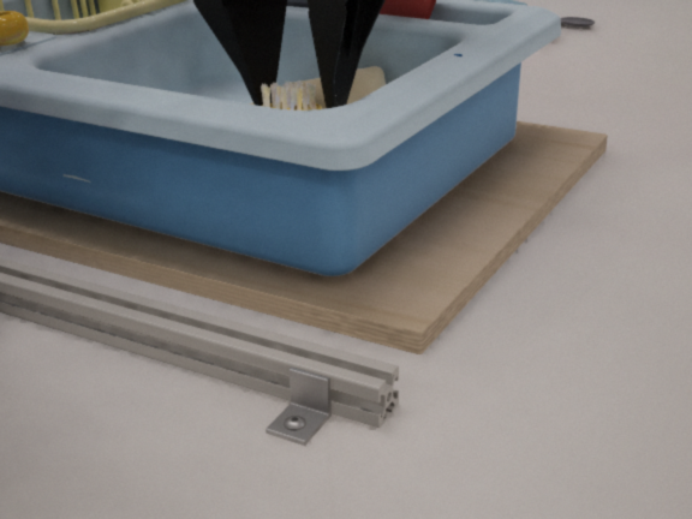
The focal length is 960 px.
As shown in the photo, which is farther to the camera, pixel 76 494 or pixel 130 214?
pixel 130 214

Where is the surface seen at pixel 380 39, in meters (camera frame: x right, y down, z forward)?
(0.021, -0.138, 0.598)

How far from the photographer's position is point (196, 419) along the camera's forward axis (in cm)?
39.6

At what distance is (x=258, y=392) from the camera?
0.413m

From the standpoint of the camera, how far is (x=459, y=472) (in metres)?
0.363

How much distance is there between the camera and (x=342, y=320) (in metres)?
0.450

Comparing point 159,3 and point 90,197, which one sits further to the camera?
point 159,3

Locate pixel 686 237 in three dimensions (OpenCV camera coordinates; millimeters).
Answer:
(189, -12, 536)

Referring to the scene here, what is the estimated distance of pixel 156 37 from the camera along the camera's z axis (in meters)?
0.623

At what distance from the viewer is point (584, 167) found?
0.615m

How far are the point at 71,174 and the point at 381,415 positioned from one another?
9.99 inches

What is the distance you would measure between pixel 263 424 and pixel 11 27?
29.6 centimetres

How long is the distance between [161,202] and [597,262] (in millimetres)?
235

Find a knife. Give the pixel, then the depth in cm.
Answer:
[6,34], 54.3 cm

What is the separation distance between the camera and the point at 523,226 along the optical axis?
529 mm

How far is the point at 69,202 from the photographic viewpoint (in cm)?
55.2

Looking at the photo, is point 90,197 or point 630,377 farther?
point 90,197

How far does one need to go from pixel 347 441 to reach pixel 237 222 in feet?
0.499
